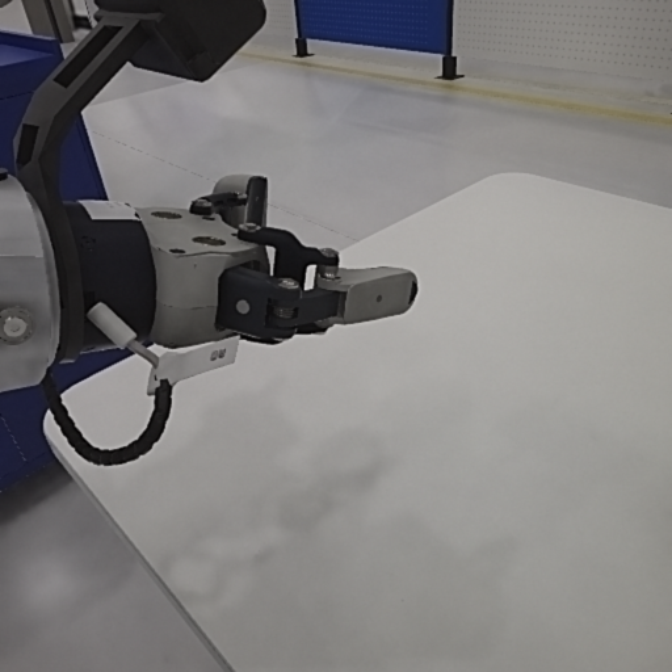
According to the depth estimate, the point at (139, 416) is 42 centimeters from the camera.
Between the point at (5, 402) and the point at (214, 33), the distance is 112 centimeters.
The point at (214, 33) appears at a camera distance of 21 centimeters.
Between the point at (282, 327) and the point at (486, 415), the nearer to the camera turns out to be the point at (282, 327).
